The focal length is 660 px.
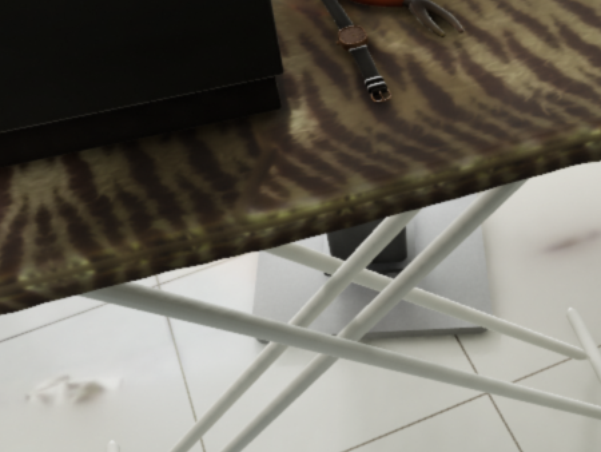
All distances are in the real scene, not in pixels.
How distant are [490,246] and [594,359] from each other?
34.3cm

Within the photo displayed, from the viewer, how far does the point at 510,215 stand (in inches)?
56.82

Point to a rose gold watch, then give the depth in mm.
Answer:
[350, 43], 485 mm

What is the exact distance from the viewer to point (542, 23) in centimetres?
47.7

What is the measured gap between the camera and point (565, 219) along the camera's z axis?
141.0cm

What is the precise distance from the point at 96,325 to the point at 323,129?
112.2 centimetres

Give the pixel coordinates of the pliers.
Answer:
(416, 7)

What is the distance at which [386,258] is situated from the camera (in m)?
1.350

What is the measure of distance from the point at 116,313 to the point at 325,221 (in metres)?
1.138

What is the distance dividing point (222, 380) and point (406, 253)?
0.454m

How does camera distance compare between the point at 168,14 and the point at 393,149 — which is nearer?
the point at 168,14

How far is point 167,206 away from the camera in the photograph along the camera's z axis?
0.407m

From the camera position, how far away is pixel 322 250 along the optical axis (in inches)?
56.15

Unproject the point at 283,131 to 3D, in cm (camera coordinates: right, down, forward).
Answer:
(-0.9, -5.8, 44.3)

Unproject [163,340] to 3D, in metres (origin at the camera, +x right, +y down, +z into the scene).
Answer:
(-0.279, 0.241, 1.376)

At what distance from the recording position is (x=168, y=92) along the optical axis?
40.7 centimetres

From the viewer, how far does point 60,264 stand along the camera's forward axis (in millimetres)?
398
